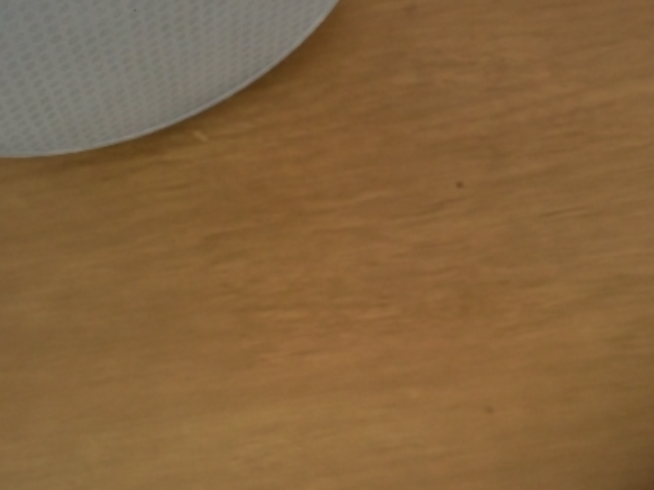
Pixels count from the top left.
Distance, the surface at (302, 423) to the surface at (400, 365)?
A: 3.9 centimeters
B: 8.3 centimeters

A: 3.9 centimeters

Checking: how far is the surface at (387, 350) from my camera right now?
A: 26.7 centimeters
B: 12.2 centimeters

A: 26.7 centimeters

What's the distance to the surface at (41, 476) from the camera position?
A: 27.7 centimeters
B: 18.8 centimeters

A: 27.7 centimeters

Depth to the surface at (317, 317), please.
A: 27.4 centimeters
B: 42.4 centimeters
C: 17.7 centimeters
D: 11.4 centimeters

A: 27.4 centimeters

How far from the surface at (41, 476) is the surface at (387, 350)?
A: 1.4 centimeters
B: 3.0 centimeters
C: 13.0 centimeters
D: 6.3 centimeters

C: 13.0 centimeters

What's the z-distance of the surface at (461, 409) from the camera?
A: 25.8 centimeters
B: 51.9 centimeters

A: 25.8 centimeters

